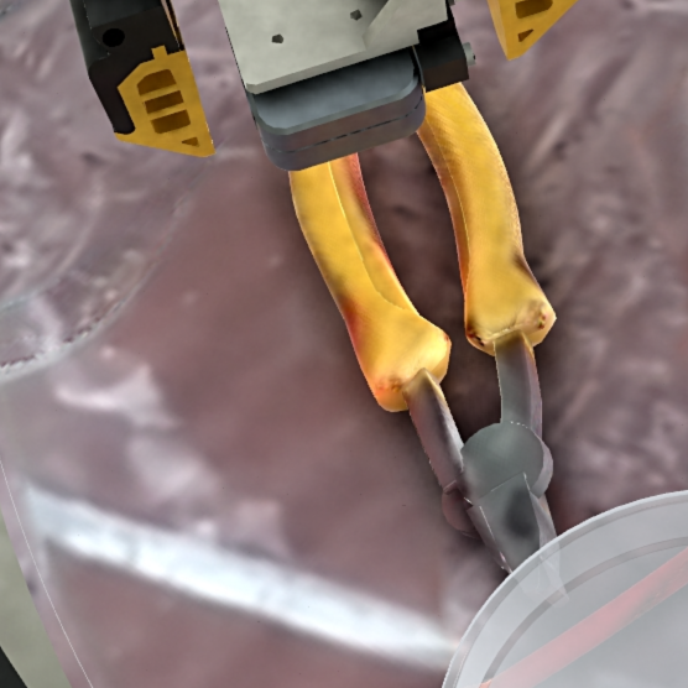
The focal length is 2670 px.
The 3D distance between the spot at pixel (103, 474) and the yellow handled pliers at (481, 207) comes to 13.5 centimetres.
As the crow flies, the spot at pixel (415, 338) to the spot at pixel (472, 551) is 6.2 centimetres.
When the yellow handled pliers at (481, 207) and the spot at pixel (290, 156) are compared by camera distance, the farther is the yellow handled pliers at (481, 207).
Of the spot at pixel (415, 338) and the spot at pixel (77, 69), the camera is farther from the spot at pixel (77, 69).
The camera is separated from the spot at pixel (103, 474) by 77.9 centimetres.
In camera coordinates, the spot at pixel (472, 551) has a depth of 74.1 centimetres.
The distance from the camera to the spot at pixel (455, 150) is 79.6 centimetres.
